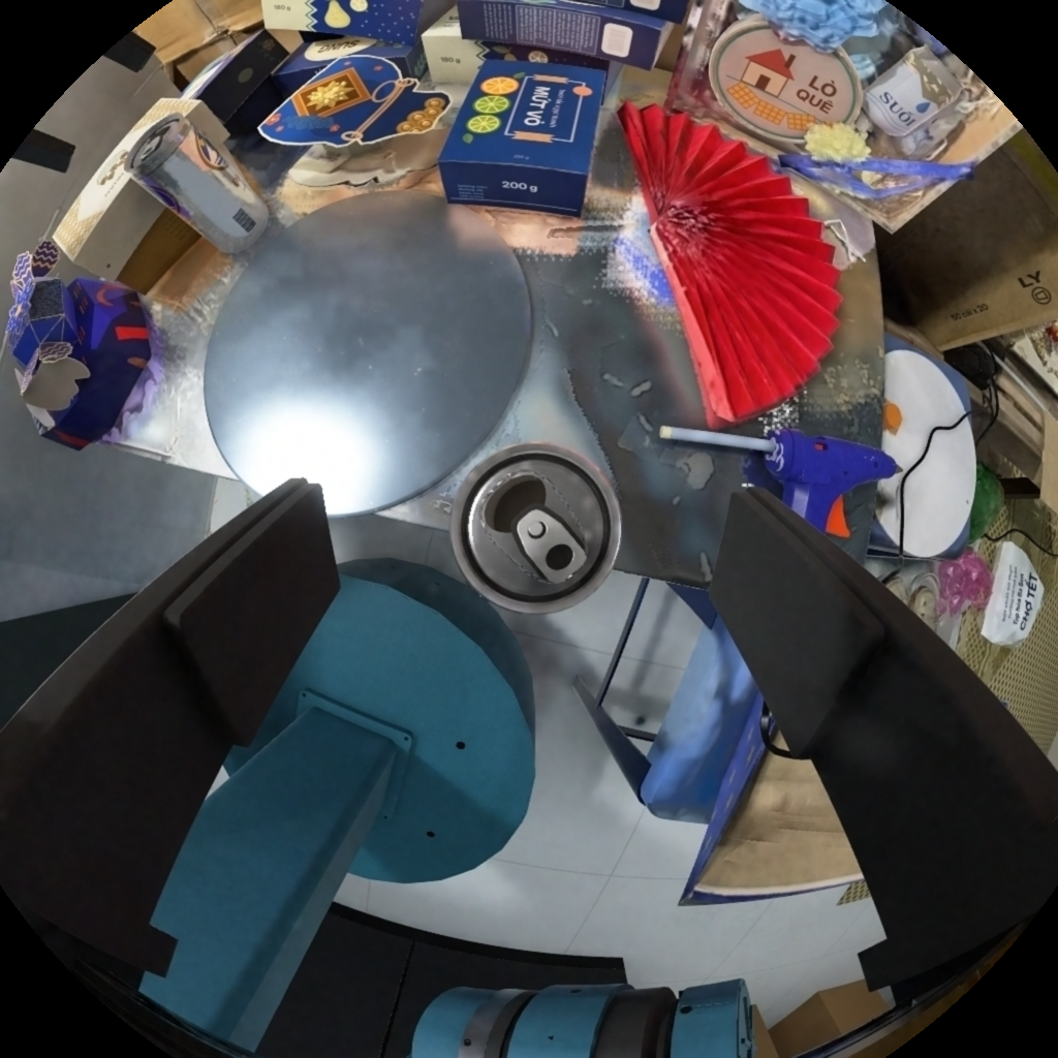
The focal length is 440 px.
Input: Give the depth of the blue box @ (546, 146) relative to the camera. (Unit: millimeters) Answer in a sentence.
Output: Relative to the camera, the blue box @ (546, 146) sits at a depth of 203 mm.
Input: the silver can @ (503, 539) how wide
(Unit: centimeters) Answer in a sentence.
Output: The true width of the silver can @ (503, 539) is 5.1 cm.
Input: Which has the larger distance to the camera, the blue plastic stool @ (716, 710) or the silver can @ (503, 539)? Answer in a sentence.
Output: For the blue plastic stool @ (716, 710) versus the silver can @ (503, 539), the deeper object is the blue plastic stool.
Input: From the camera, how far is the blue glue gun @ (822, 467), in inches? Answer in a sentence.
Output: The distance from the camera to the blue glue gun @ (822, 467) is 8.9 in.
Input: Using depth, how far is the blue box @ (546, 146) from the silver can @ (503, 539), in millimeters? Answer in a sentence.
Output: Taking depth into account, the blue box @ (546, 146) and the silver can @ (503, 539) are 255 mm apart.
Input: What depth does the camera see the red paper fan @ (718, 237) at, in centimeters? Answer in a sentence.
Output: The z-distance from the camera to the red paper fan @ (718, 237) is 23.6 cm.
